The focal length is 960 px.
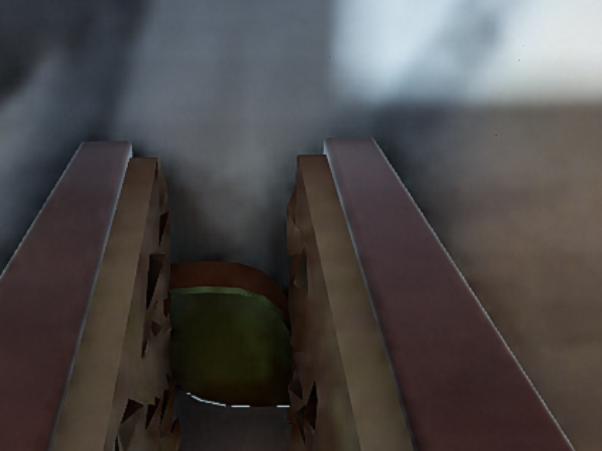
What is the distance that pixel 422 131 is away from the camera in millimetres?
69

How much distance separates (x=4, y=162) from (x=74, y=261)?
0.072ft

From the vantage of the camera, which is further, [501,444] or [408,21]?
[408,21]

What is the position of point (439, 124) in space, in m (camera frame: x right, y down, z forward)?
(0.010, -0.007, 0.069)

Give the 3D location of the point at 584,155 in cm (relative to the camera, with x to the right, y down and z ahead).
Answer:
(2.0, -0.5, 7.1)

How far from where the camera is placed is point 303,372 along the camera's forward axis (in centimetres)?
5.7

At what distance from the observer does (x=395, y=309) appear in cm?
4.5

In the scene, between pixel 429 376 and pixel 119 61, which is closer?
pixel 429 376

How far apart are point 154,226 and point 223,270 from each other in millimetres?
10

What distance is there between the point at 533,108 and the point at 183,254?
27 millimetres

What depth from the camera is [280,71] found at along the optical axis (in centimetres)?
6.7

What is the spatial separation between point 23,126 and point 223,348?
2.1cm

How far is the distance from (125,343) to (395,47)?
32mm

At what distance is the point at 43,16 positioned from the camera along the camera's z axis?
6.4 centimetres

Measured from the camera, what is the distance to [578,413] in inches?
3.14

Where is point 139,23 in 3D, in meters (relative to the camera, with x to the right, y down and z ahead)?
(-0.011, -0.014, 0.064)

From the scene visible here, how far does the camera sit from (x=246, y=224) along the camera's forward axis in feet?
0.23

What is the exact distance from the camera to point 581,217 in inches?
2.86

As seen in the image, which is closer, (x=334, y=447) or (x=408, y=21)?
(x=334, y=447)

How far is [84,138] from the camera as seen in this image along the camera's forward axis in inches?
2.65
